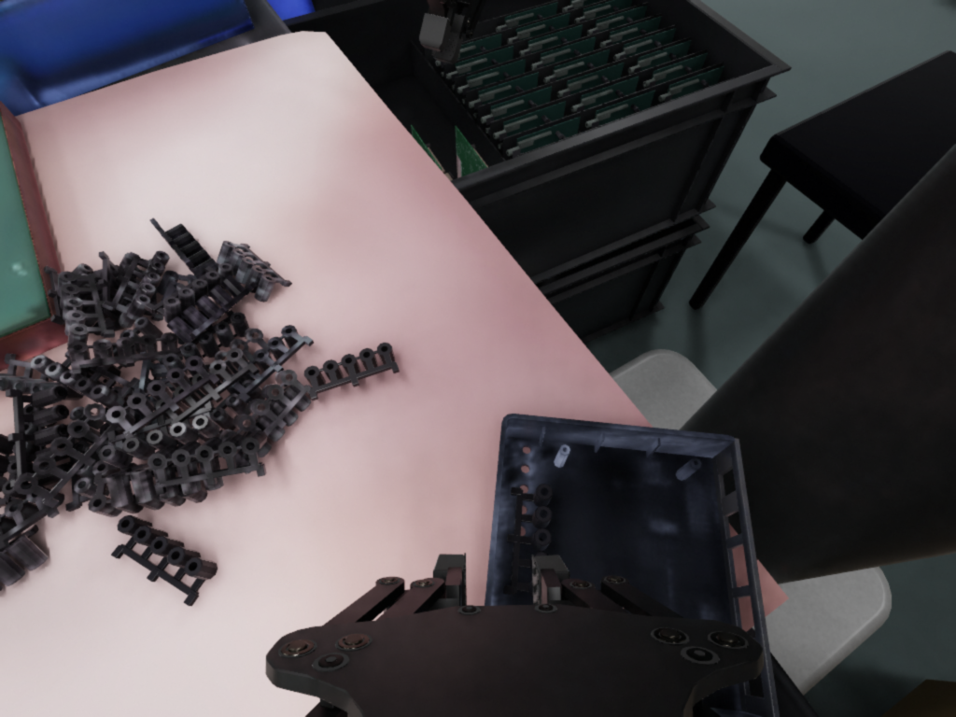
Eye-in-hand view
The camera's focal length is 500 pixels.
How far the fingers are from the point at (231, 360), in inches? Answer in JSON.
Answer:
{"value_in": 7.1}
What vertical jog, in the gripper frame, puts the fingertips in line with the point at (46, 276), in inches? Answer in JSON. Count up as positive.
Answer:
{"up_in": 5.1}
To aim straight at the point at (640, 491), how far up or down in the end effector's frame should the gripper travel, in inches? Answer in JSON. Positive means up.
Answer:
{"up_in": 0.5}
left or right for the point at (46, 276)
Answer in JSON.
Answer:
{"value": "left"}
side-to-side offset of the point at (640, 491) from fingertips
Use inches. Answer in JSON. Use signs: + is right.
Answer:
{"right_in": 2.9}
